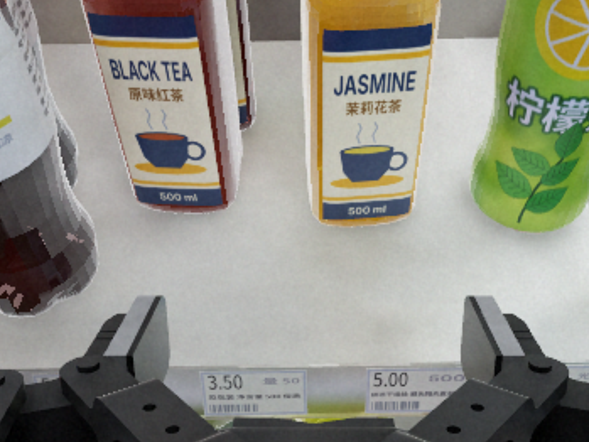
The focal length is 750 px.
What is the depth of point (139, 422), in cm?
13.3
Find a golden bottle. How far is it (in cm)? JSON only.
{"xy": [377, 54], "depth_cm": 31.7}
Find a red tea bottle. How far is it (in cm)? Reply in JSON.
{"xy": [191, 86], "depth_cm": 34.2}
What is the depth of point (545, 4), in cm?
30.4
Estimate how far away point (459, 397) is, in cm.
14.0
